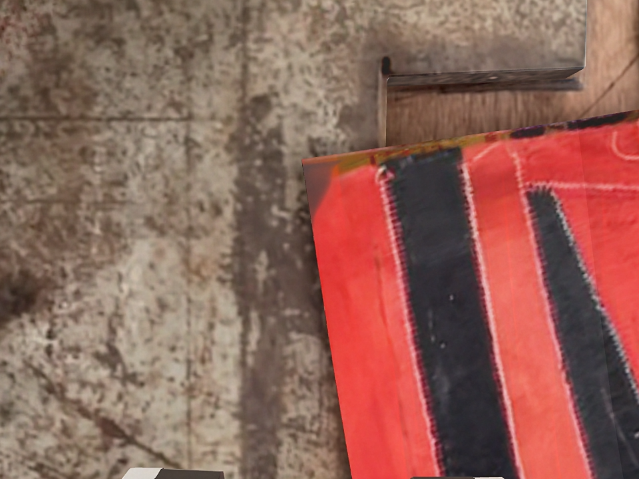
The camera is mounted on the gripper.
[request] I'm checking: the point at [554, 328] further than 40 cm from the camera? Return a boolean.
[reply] false
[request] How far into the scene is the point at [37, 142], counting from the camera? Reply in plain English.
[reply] Approximately 18.5 cm.
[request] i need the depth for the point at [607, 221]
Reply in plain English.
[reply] Depth: 19.0 cm.
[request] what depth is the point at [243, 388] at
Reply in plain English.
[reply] The camera is 18.7 cm from the point at [243, 388].
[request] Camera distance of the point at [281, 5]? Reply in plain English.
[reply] 18.4 cm.
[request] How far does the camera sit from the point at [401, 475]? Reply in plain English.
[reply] The depth is 18.5 cm.
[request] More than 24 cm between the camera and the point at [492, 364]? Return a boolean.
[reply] false
